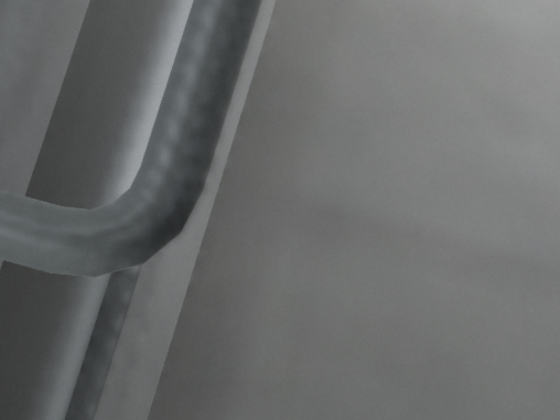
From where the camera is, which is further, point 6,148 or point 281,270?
point 281,270

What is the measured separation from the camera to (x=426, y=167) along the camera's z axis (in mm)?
730

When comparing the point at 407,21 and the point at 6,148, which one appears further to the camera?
the point at 407,21

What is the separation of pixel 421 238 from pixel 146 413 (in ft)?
0.394

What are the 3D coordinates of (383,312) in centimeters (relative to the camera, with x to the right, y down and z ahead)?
(2.7, 2.7, 71.6)

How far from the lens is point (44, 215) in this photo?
344 mm

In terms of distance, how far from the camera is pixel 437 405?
0.708m

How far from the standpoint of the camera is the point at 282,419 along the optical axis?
27.81 inches

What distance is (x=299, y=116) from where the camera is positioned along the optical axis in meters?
0.735

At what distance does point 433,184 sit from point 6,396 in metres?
0.285

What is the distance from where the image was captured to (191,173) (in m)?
0.347

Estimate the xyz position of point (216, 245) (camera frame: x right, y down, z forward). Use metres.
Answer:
(-0.017, 0.009, 0.722)

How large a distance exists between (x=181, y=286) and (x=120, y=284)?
86 mm

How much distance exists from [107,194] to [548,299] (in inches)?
9.03

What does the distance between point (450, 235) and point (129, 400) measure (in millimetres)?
156

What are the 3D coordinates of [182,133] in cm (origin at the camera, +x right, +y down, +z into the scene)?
(-1.3, -1.0, 34.8)

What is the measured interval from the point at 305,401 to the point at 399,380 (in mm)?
25

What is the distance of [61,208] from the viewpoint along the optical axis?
0.346 meters

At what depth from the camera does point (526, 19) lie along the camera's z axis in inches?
29.34

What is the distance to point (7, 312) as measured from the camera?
0.440 meters
